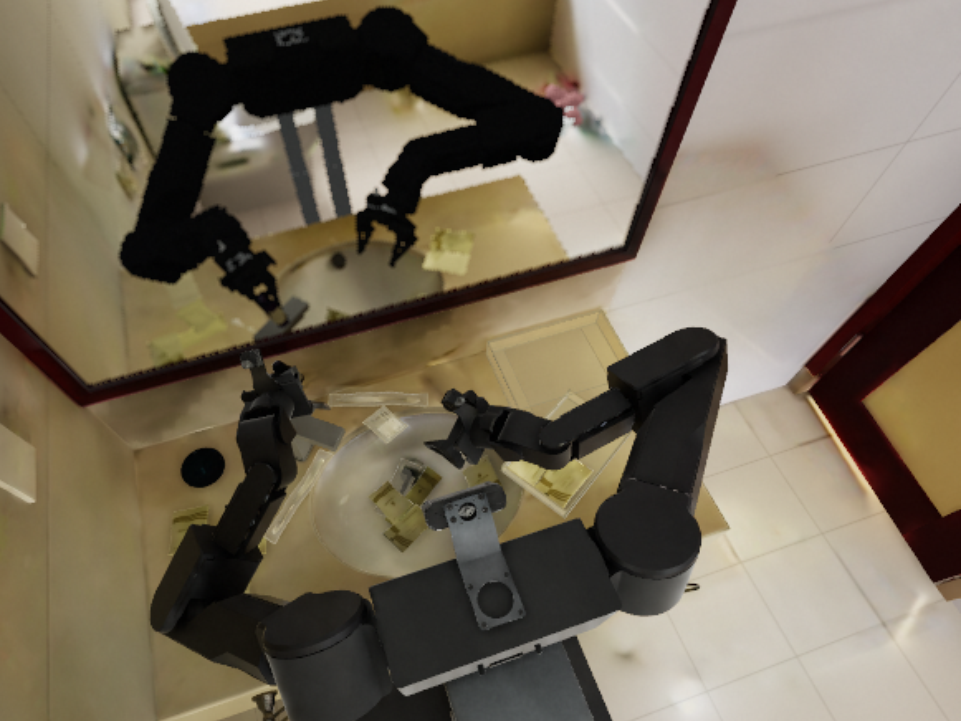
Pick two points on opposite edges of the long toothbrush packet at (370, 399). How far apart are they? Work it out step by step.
Actual size ≈ 21.2 cm
Endpoints: (329, 399), (427, 399)
Size in the image = 427 - 329 = 98 px
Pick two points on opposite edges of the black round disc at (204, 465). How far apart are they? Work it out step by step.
Actual size ≈ 8.7 cm
Endpoints: (187, 483), (218, 451)
Size in the image = √((218 - 187)² + (483 - 451)²) = 45 px
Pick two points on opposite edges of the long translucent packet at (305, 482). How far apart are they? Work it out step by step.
Actual size ≈ 20.9 cm
Endpoints: (268, 540), (326, 451)
Size in the image = √((326 - 268)² + (540 - 451)²) = 106 px
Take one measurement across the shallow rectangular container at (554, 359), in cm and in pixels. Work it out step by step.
Actual size ≈ 28.1 cm
Endpoints: (498, 383), (616, 333)
Size in the image = √((616 - 498)² + (383 - 333)²) = 128 px
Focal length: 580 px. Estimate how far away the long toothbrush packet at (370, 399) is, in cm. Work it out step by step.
Depth = focal length × actual size / size in the image = 580 × 21.2 / 98 = 125.5 cm
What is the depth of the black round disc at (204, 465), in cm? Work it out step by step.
Depth = focal length × actual size / size in the image = 580 × 8.7 / 45 = 112.1 cm
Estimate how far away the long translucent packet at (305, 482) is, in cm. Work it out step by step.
Depth = focal length × actual size / size in the image = 580 × 20.9 / 106 = 114.4 cm
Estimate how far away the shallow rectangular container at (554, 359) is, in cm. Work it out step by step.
Depth = focal length × actual size / size in the image = 580 × 28.1 / 128 = 127.3 cm
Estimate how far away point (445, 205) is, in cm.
91.0
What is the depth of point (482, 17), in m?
0.684
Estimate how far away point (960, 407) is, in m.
1.586
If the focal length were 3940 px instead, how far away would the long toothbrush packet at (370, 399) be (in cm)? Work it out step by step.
Depth = focal length × actual size / size in the image = 3940 × 21.2 / 98 = 852.3 cm
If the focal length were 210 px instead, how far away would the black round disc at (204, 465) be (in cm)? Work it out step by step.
Depth = focal length × actual size / size in the image = 210 × 8.7 / 45 = 40.6 cm
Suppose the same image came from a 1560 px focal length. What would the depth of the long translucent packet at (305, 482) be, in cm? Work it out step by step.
Depth = focal length × actual size / size in the image = 1560 × 20.9 / 106 = 307.6 cm
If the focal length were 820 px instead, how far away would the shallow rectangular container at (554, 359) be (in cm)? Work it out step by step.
Depth = focal length × actual size / size in the image = 820 × 28.1 / 128 = 180.0 cm
